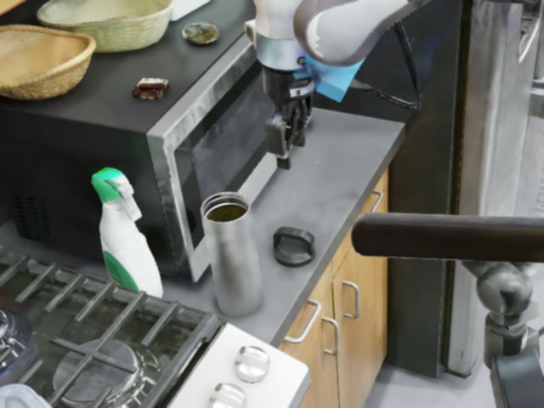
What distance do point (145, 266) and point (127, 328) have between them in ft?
0.327

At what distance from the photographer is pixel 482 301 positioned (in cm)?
57.6

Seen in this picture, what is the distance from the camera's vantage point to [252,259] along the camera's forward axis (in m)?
1.104

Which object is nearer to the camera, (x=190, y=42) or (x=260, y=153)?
(x=190, y=42)

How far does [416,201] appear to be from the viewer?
5.538 ft

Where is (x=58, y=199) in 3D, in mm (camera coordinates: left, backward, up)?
(358, -1215, 8)

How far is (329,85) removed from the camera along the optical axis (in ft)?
3.172

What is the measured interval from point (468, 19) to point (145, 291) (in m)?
0.790

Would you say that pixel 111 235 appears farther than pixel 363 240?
Yes

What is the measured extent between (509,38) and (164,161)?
28.85 inches

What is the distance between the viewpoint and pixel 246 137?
1.286m

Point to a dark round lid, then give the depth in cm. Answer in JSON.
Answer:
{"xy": [297, 252], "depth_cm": 124.5}

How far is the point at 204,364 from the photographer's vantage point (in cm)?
99.5

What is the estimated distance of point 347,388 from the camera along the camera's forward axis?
1.718m

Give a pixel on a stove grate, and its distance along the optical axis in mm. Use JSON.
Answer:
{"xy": [90, 285], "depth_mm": 1133}

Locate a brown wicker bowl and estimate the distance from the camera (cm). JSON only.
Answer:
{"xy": [27, 71], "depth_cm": 120.5}

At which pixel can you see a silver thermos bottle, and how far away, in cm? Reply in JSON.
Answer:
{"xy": [240, 291], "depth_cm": 112.6}

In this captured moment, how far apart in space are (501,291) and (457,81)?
0.971 meters

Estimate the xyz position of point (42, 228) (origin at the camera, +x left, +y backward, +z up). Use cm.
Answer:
(40.6, -128.6, -4.3)

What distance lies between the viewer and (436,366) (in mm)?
2006

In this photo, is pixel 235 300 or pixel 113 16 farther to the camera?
pixel 113 16
